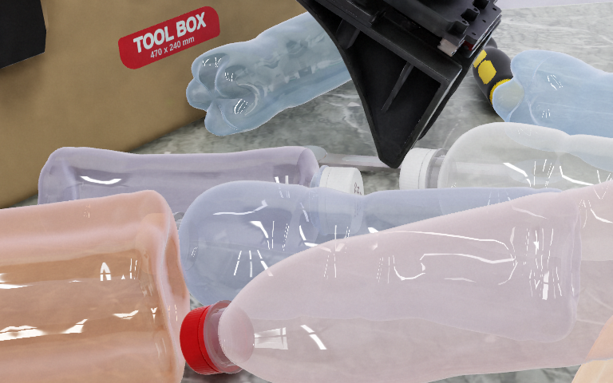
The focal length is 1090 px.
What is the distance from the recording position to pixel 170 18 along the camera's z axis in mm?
707

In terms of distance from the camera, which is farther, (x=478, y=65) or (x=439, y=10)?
(x=478, y=65)

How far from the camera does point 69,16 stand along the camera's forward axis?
0.650 metres

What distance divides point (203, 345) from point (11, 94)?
24.9cm

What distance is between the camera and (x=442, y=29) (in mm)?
557

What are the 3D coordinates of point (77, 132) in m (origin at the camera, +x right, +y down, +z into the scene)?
(-0.143, -0.037, 0.681)

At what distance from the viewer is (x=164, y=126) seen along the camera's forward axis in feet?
2.406

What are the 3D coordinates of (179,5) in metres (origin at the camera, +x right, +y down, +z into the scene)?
(-0.083, -0.121, 0.709)

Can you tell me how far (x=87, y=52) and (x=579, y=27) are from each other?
390 millimetres

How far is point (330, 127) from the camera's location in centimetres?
72.3

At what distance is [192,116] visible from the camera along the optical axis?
749 millimetres

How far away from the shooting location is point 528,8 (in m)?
0.901

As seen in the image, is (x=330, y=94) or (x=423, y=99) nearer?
(x=423, y=99)

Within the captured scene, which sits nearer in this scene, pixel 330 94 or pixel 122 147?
pixel 122 147

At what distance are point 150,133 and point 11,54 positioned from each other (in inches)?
5.60

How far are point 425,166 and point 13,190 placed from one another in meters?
0.261

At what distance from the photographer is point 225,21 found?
2.441 ft

